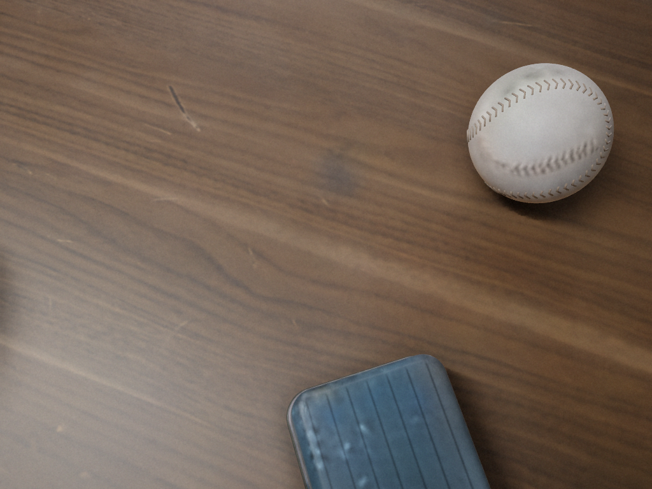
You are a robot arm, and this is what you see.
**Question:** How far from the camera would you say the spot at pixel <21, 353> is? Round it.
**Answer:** 31 cm

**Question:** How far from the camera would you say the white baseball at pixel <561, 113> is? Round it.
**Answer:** 29 cm

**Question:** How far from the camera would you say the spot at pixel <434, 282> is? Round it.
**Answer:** 33 cm

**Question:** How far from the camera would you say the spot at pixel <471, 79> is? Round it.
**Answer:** 38 cm

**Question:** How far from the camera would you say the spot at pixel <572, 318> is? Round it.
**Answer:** 33 cm

